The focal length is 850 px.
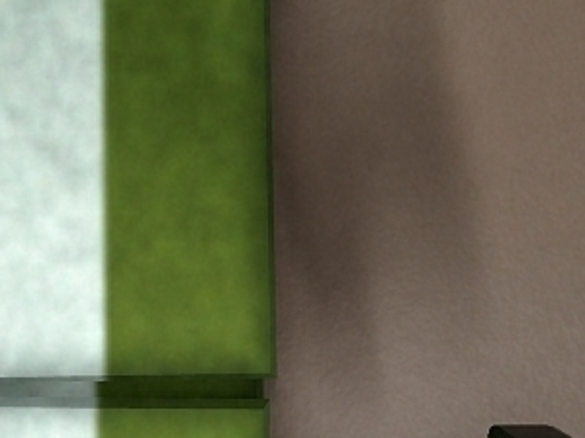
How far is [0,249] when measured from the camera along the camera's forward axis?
0.431 ft

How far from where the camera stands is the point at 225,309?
135mm

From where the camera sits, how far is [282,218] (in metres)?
0.146

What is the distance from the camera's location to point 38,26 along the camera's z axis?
0.132 meters

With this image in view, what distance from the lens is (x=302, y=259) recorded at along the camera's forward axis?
0.480 feet

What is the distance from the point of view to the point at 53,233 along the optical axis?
13.2cm

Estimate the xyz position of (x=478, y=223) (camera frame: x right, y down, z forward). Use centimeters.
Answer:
(3.1, 0.1, 15.0)

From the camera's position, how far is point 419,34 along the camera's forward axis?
5.86 inches

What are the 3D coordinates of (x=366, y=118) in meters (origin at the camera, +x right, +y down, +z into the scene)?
(0.013, -0.018, 0.148)

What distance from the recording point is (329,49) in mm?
147

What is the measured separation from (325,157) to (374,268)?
0.021m

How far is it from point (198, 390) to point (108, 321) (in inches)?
0.75

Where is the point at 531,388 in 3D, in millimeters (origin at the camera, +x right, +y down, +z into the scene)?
(40, 28, 151)

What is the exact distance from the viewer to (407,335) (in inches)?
5.84
